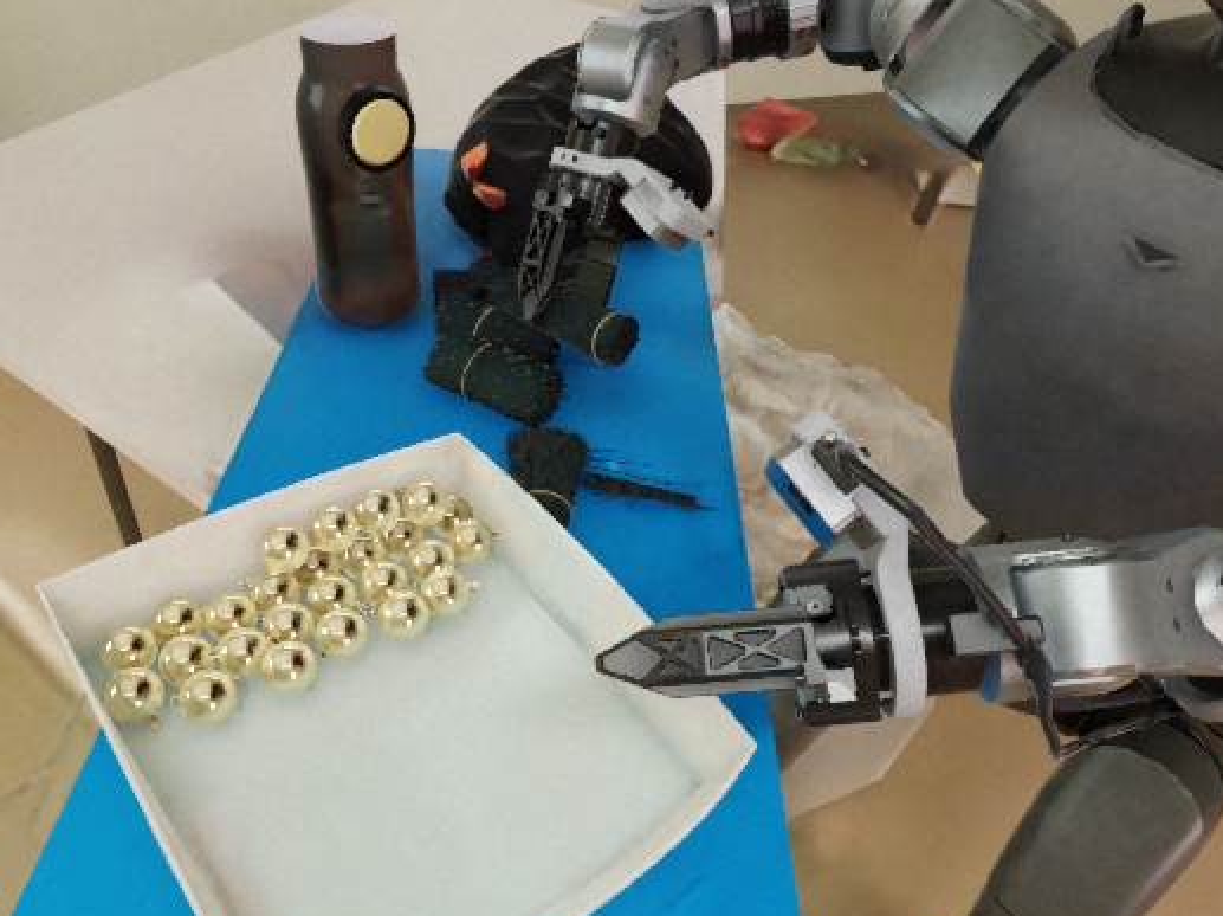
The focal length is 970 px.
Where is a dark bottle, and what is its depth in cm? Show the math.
Location: (365, 84)
Edges: (352, 17), (362, 331)
Size in pixels = √((362 − 352)² + (331 − 17)²) = 314 px
Physical size ≈ 25.8 cm
Distance from the camera = focal length × physical size / size in pixels = 970 × 25.8 / 314 = 79.7 cm
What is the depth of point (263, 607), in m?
0.607
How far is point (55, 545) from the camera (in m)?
1.697
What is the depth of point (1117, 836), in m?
0.641
